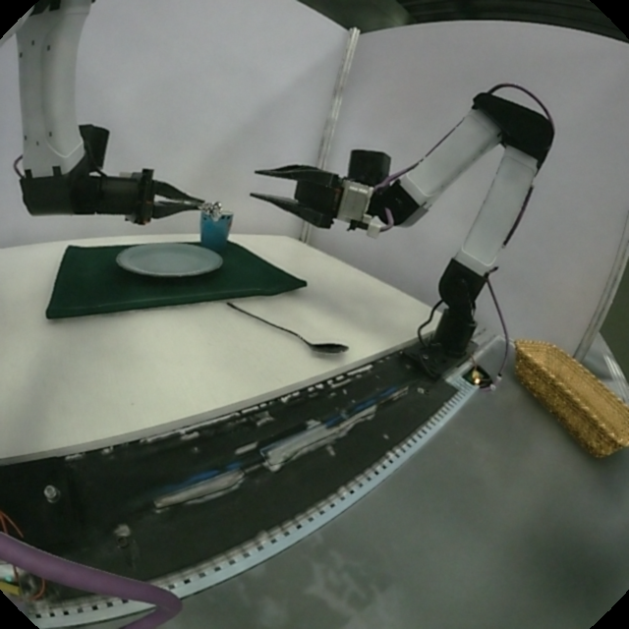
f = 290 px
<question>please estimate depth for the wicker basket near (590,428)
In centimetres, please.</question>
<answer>25.5 centimetres.</answer>
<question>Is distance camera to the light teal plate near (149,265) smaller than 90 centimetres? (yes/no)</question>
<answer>Yes.</answer>
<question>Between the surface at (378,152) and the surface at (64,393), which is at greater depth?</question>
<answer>The surface at (378,152).</answer>
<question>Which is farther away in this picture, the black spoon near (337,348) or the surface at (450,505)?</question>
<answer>The black spoon near (337,348).</answer>
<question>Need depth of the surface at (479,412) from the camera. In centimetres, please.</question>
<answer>32.6 centimetres.</answer>
